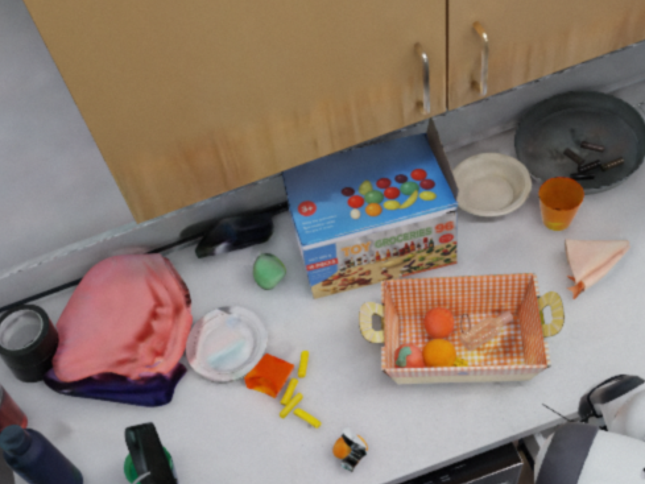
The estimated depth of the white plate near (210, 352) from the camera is 5.3 ft.
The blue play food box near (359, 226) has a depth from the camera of 4.9 ft.
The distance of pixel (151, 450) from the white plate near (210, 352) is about 1.7 ft.
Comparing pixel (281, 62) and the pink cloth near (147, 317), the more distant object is the pink cloth near (147, 317).
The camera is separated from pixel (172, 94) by 3.3 ft.
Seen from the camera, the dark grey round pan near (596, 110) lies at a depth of 5.9 ft.
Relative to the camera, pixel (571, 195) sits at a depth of 5.4 ft.
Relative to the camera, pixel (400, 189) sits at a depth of 5.1 ft.
